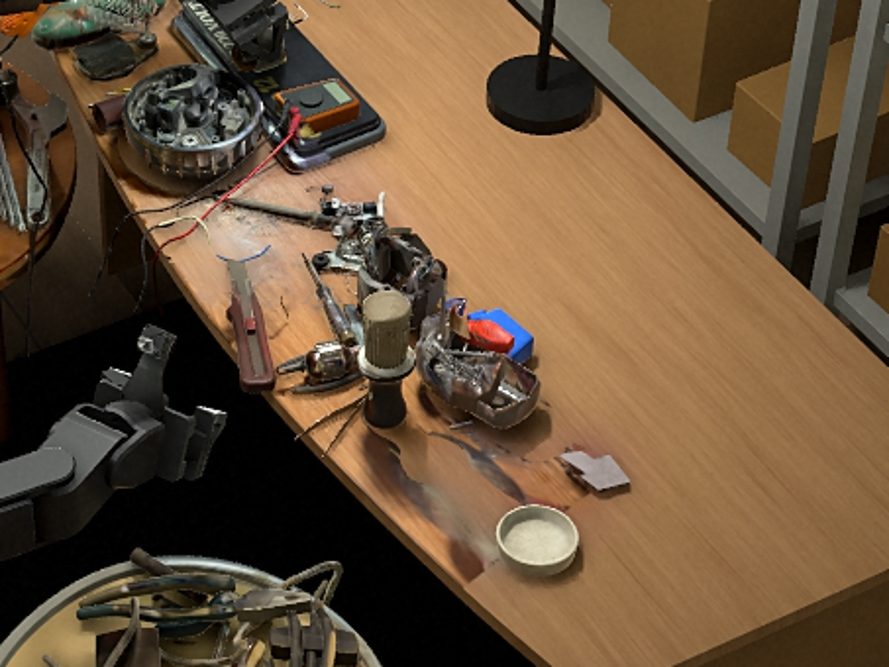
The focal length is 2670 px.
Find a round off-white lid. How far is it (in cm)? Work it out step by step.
Pixel: (546, 534)
Opposite edges: (496, 540), (578, 540)
Size in the image = 578 - 496 = 82 px
Actual size ≈ 7.6 cm
Distance from the camera = focal length * actual size / size in the image = 2670 * 7.6 / 82 = 247.5 cm
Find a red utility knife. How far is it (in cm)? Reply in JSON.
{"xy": [261, 379], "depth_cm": 264.3}
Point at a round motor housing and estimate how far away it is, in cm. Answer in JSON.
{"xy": [216, 140], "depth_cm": 284.5}
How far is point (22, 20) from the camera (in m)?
2.918
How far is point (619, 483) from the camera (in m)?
2.532
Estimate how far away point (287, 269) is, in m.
2.785
